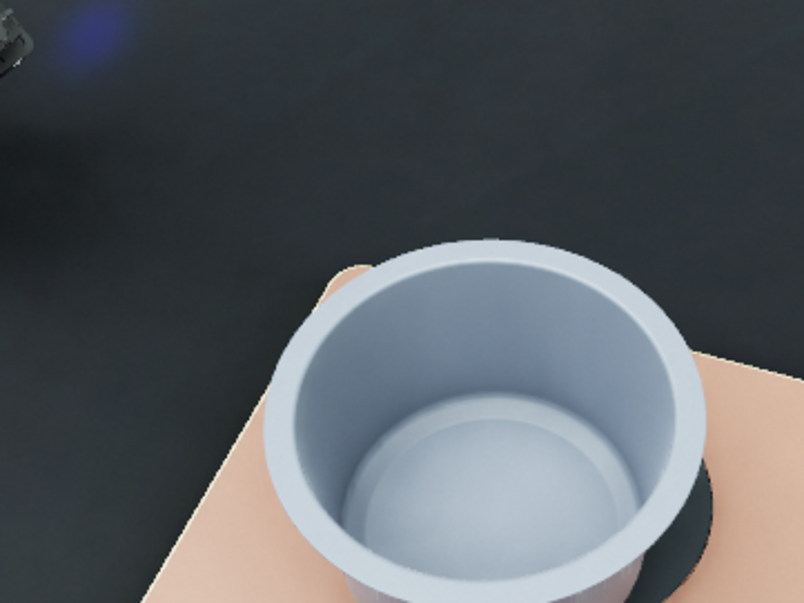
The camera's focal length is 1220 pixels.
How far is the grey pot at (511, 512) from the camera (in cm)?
37.9
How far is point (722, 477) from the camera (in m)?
0.430
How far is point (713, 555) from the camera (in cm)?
41.0
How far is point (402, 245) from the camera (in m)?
0.523
